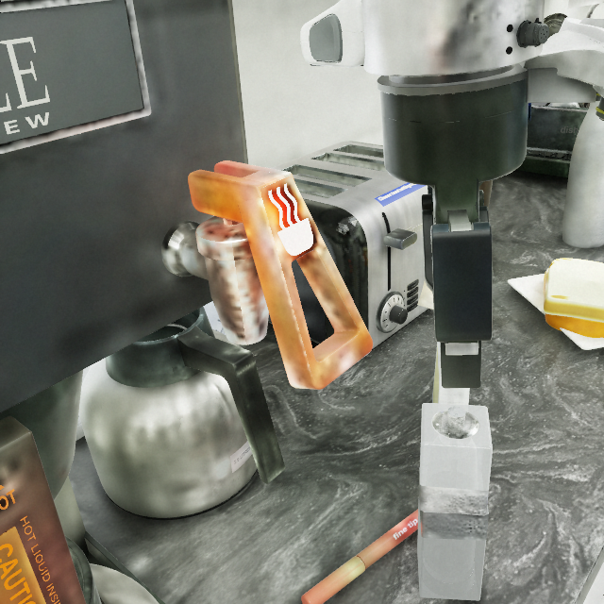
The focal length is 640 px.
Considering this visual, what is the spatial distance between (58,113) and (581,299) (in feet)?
2.362

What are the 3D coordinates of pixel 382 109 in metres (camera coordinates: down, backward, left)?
(-0.100, -0.335, -0.042)

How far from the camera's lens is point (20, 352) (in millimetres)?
171

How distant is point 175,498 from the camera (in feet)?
1.839

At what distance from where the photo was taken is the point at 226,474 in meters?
0.573

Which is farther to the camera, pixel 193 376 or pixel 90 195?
pixel 193 376

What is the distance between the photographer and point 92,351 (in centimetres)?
18.9

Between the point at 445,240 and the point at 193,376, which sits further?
the point at 193,376

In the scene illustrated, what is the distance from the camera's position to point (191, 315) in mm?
596

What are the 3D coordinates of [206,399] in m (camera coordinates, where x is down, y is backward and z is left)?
(0.082, -0.543, 0.081)

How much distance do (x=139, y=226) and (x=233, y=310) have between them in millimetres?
37

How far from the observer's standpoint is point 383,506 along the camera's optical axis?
1.884ft

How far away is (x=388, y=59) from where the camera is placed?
302 mm

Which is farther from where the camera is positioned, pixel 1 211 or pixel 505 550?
pixel 505 550

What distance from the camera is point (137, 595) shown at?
369mm

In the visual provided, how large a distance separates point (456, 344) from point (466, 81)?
0.426 ft

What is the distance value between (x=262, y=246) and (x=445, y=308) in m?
0.165

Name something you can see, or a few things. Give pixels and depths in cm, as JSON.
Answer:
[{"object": "red marker", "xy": [398, 534], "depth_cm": 53.0}, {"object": "translucent grey container", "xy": [459, 557], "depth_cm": 46.5}, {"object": "food slab", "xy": [585, 330], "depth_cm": 76.6}]
